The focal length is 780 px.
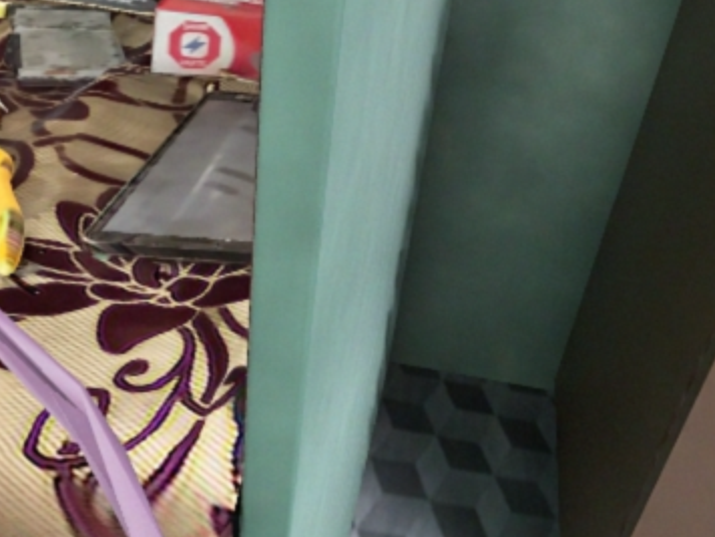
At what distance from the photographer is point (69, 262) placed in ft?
1.43

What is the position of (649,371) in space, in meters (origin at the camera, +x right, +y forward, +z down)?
(0.301, 0.769, 0.106)

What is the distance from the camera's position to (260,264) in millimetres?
261

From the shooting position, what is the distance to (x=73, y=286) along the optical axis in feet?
1.38

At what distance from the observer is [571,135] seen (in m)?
1.05

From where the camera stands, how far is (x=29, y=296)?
0.41 metres

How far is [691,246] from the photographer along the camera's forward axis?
70.2 centimetres

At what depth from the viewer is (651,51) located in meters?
0.95

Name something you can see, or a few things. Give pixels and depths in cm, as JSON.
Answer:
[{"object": "red box", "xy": [207, 31], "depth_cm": 59.8}]

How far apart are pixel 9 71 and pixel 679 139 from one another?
623 mm

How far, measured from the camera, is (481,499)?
113.9 centimetres

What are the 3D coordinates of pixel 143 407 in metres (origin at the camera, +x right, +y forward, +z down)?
(-0.084, 0.350, 0.056)
